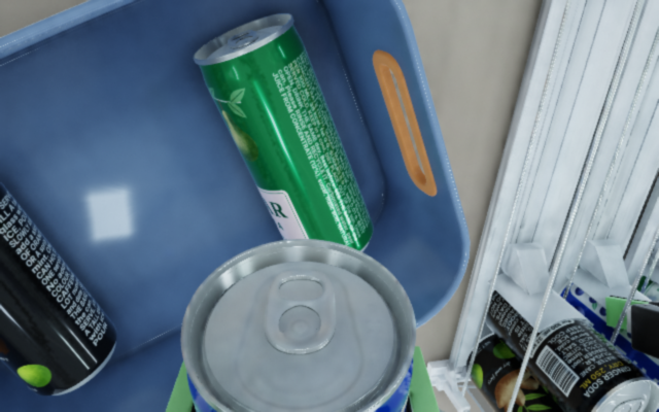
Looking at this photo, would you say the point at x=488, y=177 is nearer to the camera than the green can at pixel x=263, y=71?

No

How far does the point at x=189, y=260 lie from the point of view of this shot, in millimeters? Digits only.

329

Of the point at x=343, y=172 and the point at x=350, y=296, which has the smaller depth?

point at x=350, y=296

